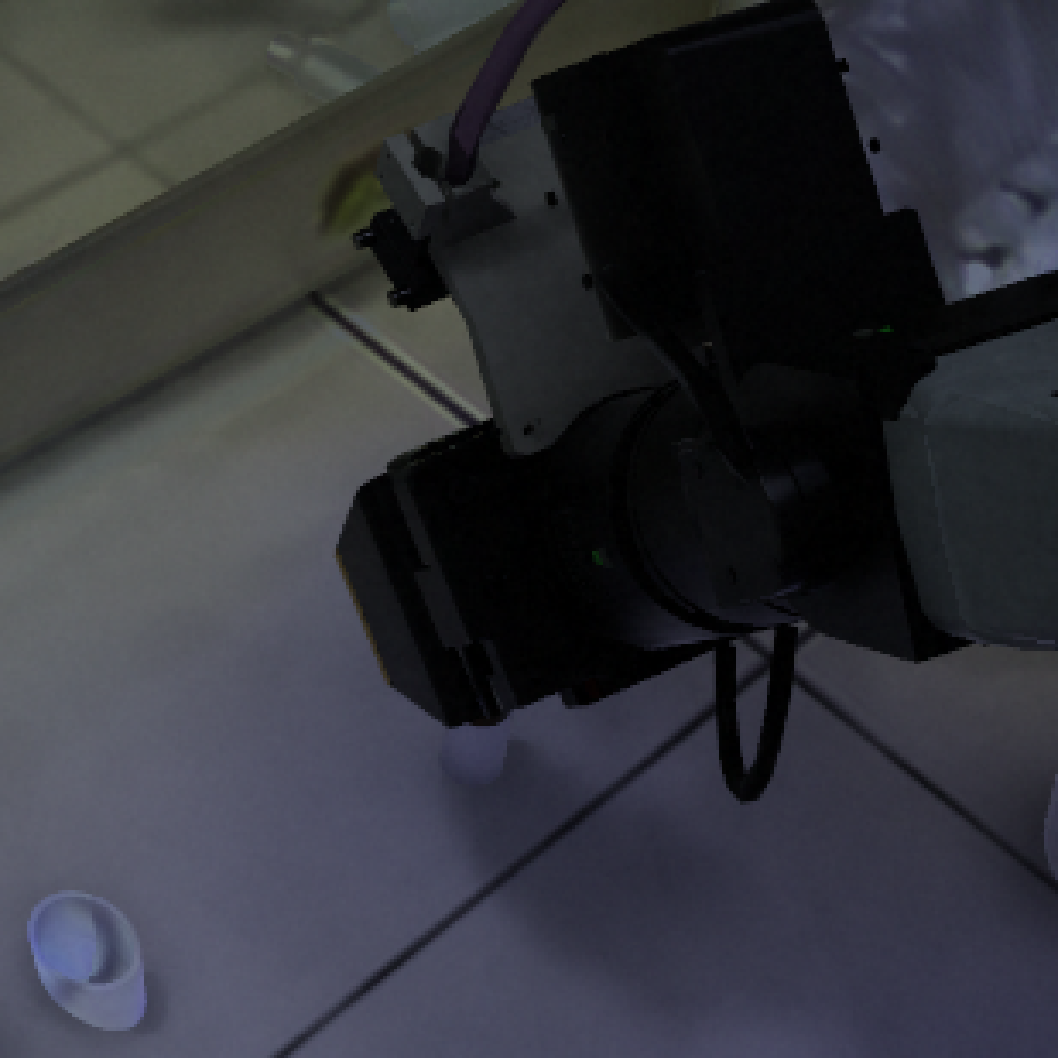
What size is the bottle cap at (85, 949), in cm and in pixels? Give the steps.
Real size ≈ 3.3 cm
Edge pixels: (77, 890), (96, 1026)
Apparent size = √((96 - 77)² + (1026 - 890)²) = 137 px
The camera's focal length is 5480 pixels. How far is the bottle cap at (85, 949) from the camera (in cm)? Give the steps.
Depth = focal length × real size / apparent size = 5480 × 3.3 / 137 = 132.0 cm
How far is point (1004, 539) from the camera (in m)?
1.018
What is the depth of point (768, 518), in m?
1.062
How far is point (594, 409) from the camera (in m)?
1.222
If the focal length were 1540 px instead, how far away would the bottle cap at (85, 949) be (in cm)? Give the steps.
Depth = focal length × real size / apparent size = 1540 × 3.3 / 137 = 37.1 cm
